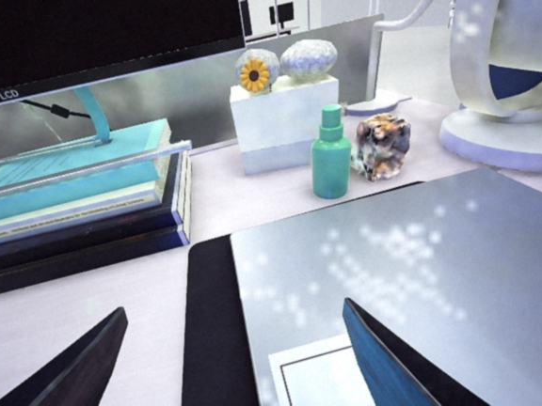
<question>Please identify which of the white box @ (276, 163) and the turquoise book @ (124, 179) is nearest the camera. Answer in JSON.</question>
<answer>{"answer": "turquoise book"}</answer>
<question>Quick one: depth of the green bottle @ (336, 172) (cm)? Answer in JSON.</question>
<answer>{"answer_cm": 30.6}</answer>
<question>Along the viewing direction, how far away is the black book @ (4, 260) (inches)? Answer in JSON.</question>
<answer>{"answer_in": 9.8}</answer>
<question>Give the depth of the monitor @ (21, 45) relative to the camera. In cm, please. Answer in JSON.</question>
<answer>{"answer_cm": 22.4}</answer>
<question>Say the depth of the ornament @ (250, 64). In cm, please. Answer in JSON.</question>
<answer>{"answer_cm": 29.9}</answer>
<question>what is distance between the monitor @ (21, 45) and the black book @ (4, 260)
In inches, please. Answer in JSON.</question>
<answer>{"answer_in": 9.2}</answer>
